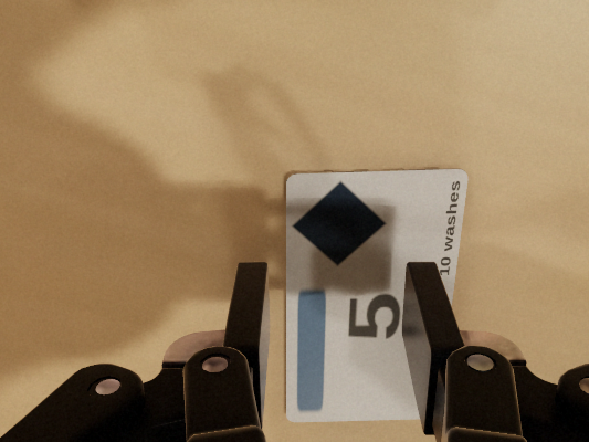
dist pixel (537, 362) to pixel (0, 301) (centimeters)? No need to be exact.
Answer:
16 cm
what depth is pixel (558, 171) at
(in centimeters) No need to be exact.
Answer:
18 cm
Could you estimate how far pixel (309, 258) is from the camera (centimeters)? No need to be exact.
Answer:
19 cm
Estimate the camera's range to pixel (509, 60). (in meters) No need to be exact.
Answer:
0.17 m
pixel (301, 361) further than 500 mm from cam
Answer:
no
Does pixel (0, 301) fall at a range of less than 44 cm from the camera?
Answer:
yes
